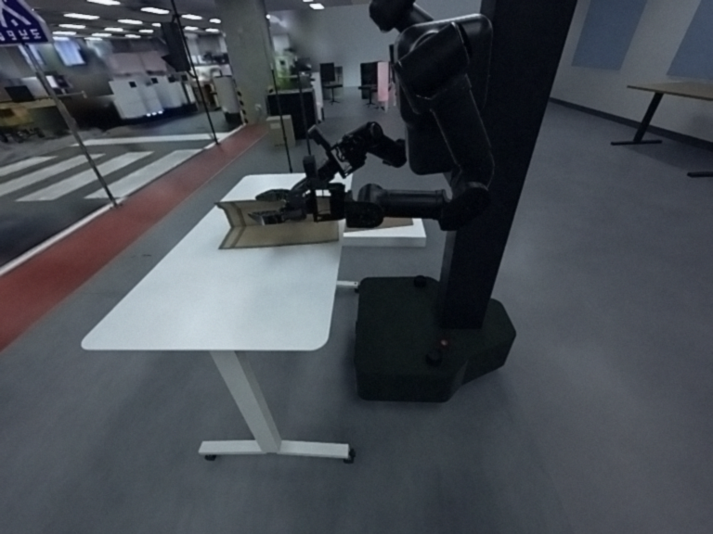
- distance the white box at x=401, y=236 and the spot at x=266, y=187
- approx 1.21 meters
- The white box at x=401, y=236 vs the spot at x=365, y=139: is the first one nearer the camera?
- nope
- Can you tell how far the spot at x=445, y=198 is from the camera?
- About 0.74 meters from the camera.
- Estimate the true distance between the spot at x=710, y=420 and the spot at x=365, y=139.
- 1.81 meters or so.
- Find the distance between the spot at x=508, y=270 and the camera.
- That's 2.11 meters.
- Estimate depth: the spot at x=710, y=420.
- Its depth is about 1.24 meters.
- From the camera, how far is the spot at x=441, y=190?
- Close to 0.78 meters.
